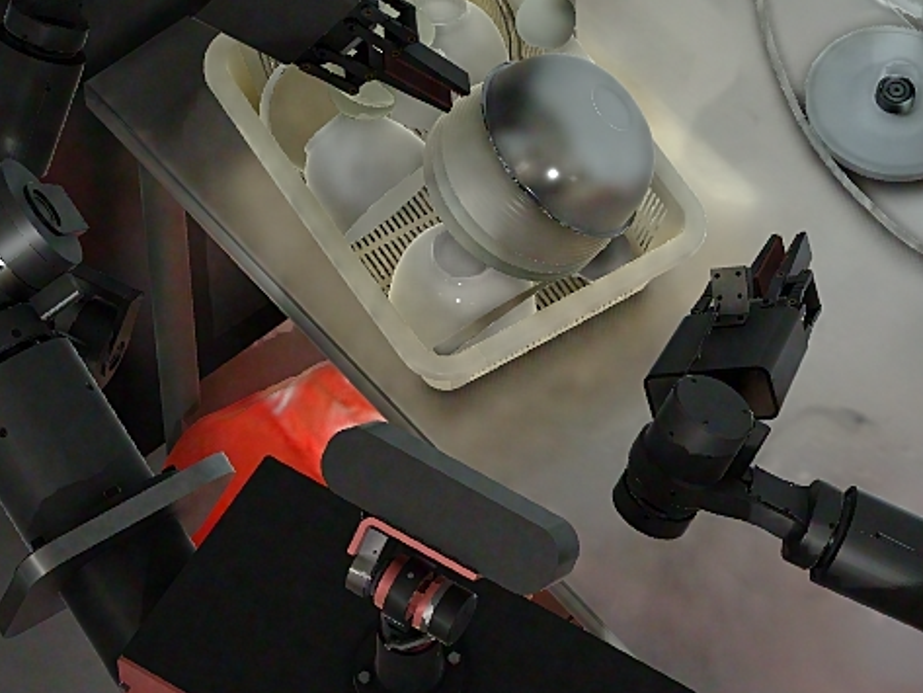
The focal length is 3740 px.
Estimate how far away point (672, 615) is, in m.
2.946
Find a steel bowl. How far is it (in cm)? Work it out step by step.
Location: (553, 145)
Endpoints: (498, 64), (638, 204)
Span in pixels = √((638 − 498)² + (204 − 64)²) = 198 px
Physical span ≈ 16.3 cm
Distance = focal length × physical span ÷ span in pixels = 3740 × 16.3 ÷ 198 = 307.9 cm
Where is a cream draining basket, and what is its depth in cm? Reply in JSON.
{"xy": [239, 82], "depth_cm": 311.2}
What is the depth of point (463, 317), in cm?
300.0
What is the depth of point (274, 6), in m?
2.826
